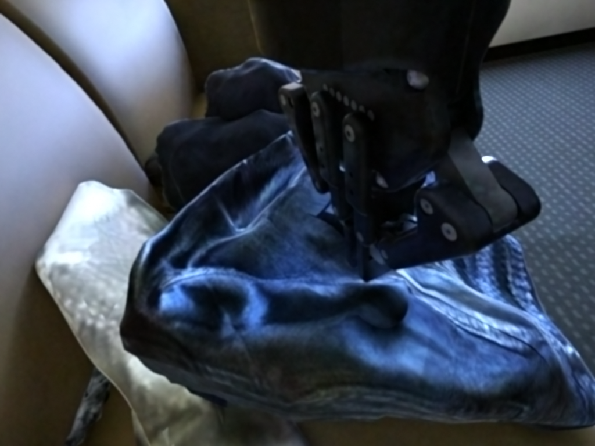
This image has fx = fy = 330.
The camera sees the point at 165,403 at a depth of 269 millimeters.
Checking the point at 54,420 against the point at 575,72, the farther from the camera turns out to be the point at 575,72.
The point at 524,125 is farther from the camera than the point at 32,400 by 1001 millimeters.
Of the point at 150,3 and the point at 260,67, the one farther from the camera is the point at 150,3.
